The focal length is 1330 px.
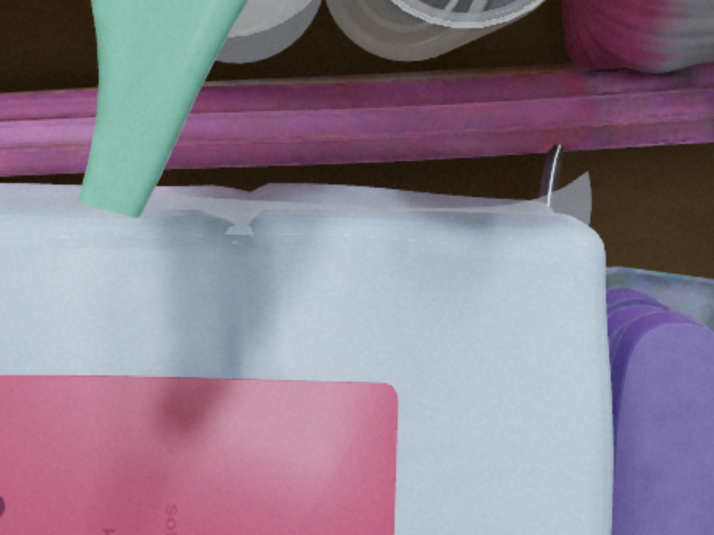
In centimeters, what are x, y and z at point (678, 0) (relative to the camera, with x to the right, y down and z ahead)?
(4.7, -3.9, 20.0)

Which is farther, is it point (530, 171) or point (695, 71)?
point (530, 171)

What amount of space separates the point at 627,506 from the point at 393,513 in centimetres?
3.7

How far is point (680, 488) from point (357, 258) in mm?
58

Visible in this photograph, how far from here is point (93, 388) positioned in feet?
0.515

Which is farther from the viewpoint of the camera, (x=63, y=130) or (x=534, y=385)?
(x=63, y=130)

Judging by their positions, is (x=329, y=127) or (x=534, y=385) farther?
(x=329, y=127)

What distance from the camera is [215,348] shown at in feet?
0.517

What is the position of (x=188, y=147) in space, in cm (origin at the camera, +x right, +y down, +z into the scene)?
(-2.5, -1.8, 19.9)

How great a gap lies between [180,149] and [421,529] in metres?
0.072

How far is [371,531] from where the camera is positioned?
0.159m

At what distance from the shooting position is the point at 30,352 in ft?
0.515

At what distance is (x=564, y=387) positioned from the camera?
6.30 inches

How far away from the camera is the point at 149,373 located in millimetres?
158

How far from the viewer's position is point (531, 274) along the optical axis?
0.520 ft

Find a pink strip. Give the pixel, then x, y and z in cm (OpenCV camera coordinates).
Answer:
[407, 129], at (0.8, -2.1, 20.3)

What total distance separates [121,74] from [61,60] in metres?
0.119

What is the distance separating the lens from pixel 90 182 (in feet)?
0.367
